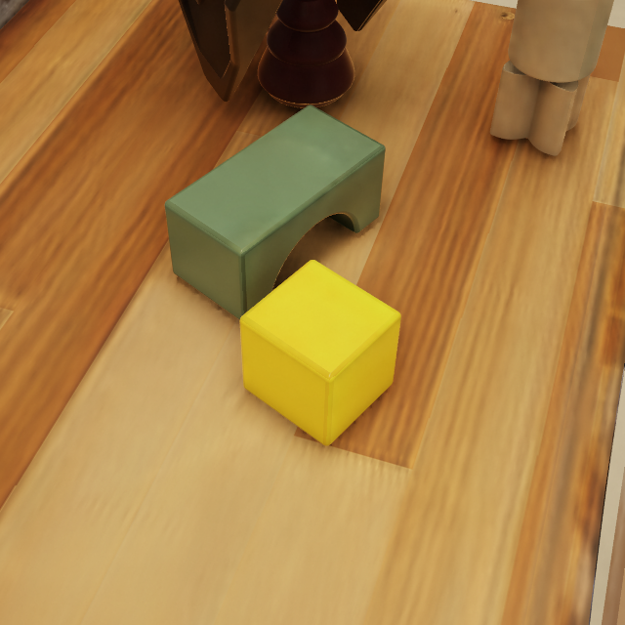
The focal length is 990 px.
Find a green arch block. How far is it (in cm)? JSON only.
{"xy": [245, 200], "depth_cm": 27.1}
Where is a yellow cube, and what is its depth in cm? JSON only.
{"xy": [306, 351], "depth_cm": 23.7}
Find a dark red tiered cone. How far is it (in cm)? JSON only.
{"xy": [308, 48], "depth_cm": 33.2}
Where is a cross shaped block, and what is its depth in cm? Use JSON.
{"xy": [539, 116], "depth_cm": 32.5}
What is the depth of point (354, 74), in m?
0.350
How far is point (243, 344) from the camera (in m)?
0.250
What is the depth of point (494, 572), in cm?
23.1
